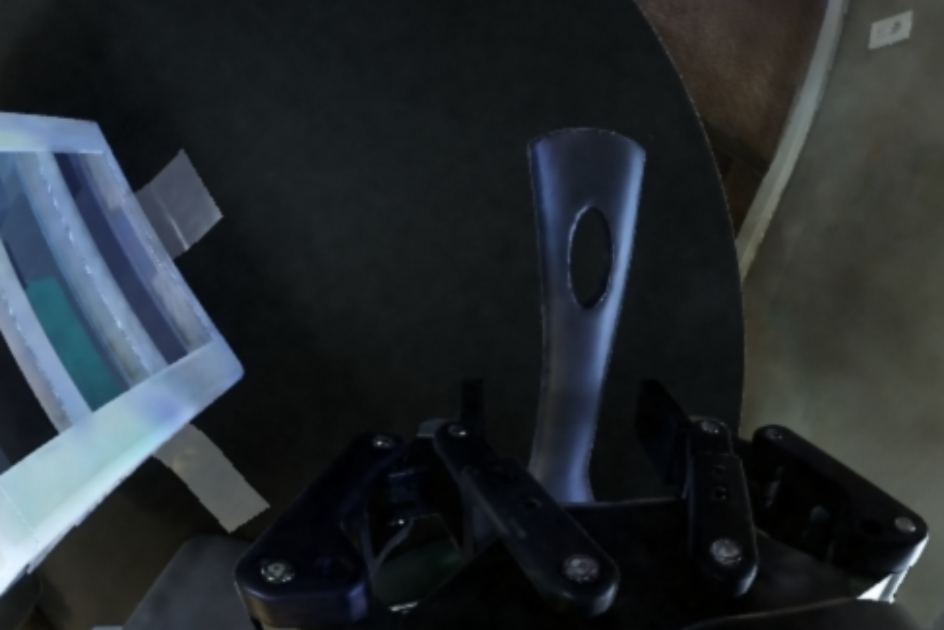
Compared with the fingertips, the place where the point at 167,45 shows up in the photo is higher.
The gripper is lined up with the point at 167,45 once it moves 21cm to the left and 17cm up.
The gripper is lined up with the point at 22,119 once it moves 26cm to the left and 14cm up.
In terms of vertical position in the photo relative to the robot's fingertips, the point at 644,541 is further down.
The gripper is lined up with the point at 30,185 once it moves 26cm to the left and 10cm up.
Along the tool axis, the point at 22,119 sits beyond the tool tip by 1cm.
